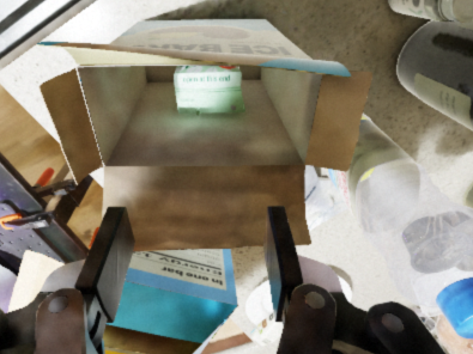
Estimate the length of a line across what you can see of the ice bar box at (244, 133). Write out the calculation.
Real size ≈ 17.5 cm
Endpoints: (58, 138), (358, 130)
Size in the image = √((358 - 58)² + (138 - 130)²) = 300 px
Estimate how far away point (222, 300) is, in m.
0.30
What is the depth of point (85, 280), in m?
0.09
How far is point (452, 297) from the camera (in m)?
0.22
